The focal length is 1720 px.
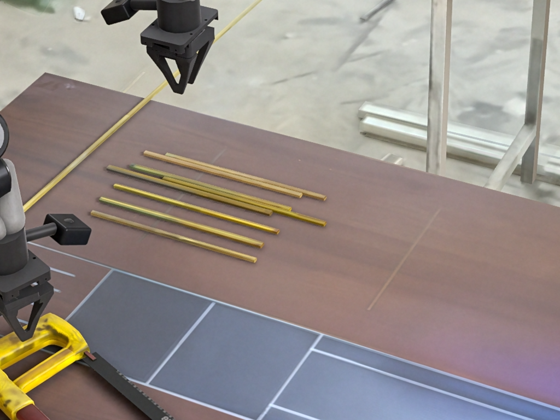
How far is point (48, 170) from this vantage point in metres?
2.359

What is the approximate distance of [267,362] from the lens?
2.030m

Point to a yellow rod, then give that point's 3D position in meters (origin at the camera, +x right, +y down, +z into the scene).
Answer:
(214, 248), at (-0.084, 0.049, 2.202)

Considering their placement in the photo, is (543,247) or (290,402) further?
(543,247)

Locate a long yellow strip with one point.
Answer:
(156, 92)

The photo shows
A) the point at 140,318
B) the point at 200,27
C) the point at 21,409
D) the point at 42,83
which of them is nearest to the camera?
the point at 21,409

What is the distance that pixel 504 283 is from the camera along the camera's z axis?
2140 mm

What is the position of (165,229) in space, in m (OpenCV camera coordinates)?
(-0.149, 0.026, 2.244)

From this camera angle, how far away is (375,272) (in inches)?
85.17

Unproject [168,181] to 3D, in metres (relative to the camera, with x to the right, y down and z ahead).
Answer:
(-0.150, -0.039, 2.325)

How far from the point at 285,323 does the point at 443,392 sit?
0.730 ft

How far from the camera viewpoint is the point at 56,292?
214.4 centimetres

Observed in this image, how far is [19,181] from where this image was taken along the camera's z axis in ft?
7.674

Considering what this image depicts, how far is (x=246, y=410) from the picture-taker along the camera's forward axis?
1.964 meters

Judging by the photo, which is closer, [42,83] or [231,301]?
[231,301]

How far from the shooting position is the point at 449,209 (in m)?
2.266

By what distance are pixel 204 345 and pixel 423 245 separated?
0.332 m

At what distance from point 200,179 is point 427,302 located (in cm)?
39.4

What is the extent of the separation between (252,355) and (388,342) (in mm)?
162
